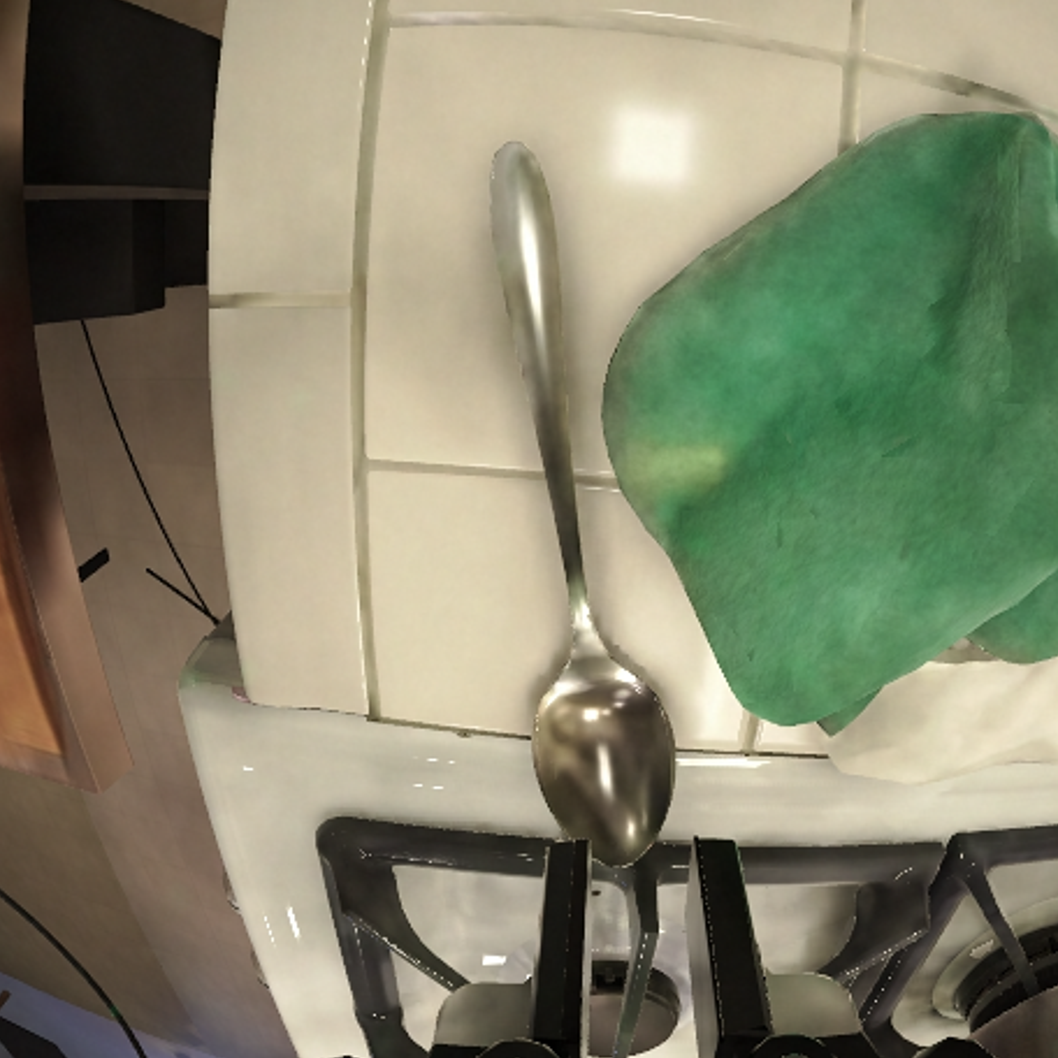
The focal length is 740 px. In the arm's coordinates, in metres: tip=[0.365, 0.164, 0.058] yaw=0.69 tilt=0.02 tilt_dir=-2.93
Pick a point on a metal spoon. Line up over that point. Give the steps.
Metal spoon: at (585, 706)
Spot straight below the gripper: (634, 627)
Error right in the image ≈ -0.013 m
Error up in the image ≈ -0.024 m
Image right, in the arm's axes = (cos(yaw), sin(yaw)) = (cos(0.69), sin(0.69)) = (0.771, 0.637)
Image up, in the arm's axes = (-sin(yaw), cos(yaw)) = (-0.637, 0.771)
Move = error right × image right + error up × image up = -0.013 × (0.771, 0.637) + (-0.024) × (-0.637, 0.771) = (0.005, -0.027) m
Target = tip + move = (0.365, 0.164) + (0.005, -0.027) = (0.370, 0.137) m
Length of the move = √(0.005² + (-0.027)²) = 0.027 m
Lined up before moving (within 0.02 m)? 0.027 ≥ 0.02, so no
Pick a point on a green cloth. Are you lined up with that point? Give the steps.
Green cloth: at (896, 328)
Spot straight below the gripper: (634, 627)
Error right in the image ≈ 0.060 m
Error up in the image ≈ 0.082 m
Image right, in the arm's axes = (cos(yaw), sin(yaw)) = (cos(0.69), sin(0.69)) = (0.771, 0.637)
Image up, in the arm's axes = (-sin(yaw), cos(yaw)) = (-0.637, 0.771)
Move = error right × image right + error up × image up = 0.060 × (0.771, 0.637) + 0.082 × (-0.637, 0.771) = (-0.006, 0.101) m
Target = tip + move = (0.365, 0.164) + (-0.006, 0.101) = (0.359, 0.265) m
Length of the move = √((-0.006)² + 0.101²) = 0.101 m
Lined up (within 0.02 m)? 0.101 ≥ 0.02, so no
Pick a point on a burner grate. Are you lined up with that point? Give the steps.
Burner grate: at (353, 841)
Spot straight below the gripper: (634, 627)
Error right in the image ≈ -0.093 m
Error up in the image ≈ -0.083 m
Image right, in the arm's axes = (cos(yaw), sin(yaw)) = (cos(0.69), sin(0.69)) = (0.771, 0.637)
Image up, in the arm's axes = (-sin(yaw), cos(yaw)) = (-0.637, 0.771)
Move = error right × image right + error up × image up = -0.093 × (0.771, 0.637) + (-0.083) × (-0.637, 0.771) = (-0.019, -0.123) m
Target = tip + move = (0.365, 0.164) + (-0.019, -0.123) = (0.346, 0.041) m
Length of the move = √((-0.019)² + (-0.123)²) = 0.124 m
Lined up (within 0.02 m)? 0.124 ≥ 0.02, so no
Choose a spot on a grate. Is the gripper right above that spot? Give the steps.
Grate: at (954, 873)
Spot straight below the gripper: (634, 627)
Error right in the image ≈ 0.123 m
Error up in the image ≈ -0.109 m
Image right, in the arm's axes = (cos(yaw), sin(yaw)) = (cos(0.69), sin(0.69)) = (0.771, 0.637)
Image up, in the arm's axes = (-sin(yaw), cos(yaw)) = (-0.637, 0.771)
Move = error right × image right + error up × image up = 0.123 × (0.771, 0.637) + (-0.109) × (-0.637, 0.771) = (0.164, -0.006) m
Target = tip + move = (0.365, 0.164) + (0.164, -0.006) = (0.529, 0.158) m
Length of the move = √(0.164² + (-0.006)²) = 0.164 m
Lined up (within 0.02 m)? 0.164 ≥ 0.02, so no
